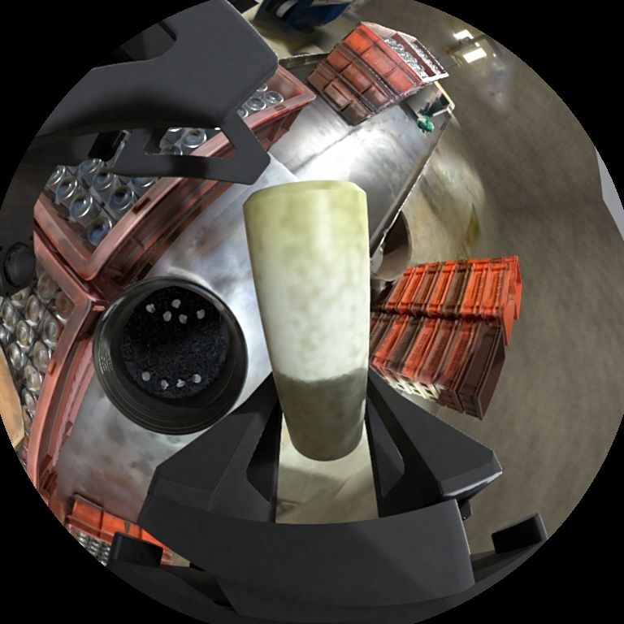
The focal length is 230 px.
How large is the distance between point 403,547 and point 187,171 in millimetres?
134

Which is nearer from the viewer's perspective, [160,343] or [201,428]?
[201,428]

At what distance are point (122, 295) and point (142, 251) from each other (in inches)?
2.77

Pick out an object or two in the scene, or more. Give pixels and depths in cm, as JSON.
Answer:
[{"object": "bucket", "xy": [197, 414], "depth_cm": 29.6}, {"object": "red crate", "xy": [397, 70], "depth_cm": 38.8}]

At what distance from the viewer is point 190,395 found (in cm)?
35.7

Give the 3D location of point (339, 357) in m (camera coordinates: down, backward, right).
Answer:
(0.014, -0.069, 0.008)

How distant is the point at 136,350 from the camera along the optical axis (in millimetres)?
300

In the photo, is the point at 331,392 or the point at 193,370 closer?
the point at 331,392

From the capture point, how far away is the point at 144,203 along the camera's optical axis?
161mm

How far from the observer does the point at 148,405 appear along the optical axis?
27.6 centimetres

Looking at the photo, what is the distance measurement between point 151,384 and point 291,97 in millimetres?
549

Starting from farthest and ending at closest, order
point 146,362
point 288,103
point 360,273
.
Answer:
1. point 146,362
2. point 288,103
3. point 360,273

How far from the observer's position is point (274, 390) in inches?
3.55

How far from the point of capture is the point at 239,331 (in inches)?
11.43

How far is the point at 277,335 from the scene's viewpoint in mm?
69

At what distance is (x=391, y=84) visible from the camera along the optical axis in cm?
45.2

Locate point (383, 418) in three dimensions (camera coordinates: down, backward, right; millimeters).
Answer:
(37, -70, 25)

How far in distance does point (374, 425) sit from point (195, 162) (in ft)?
0.45
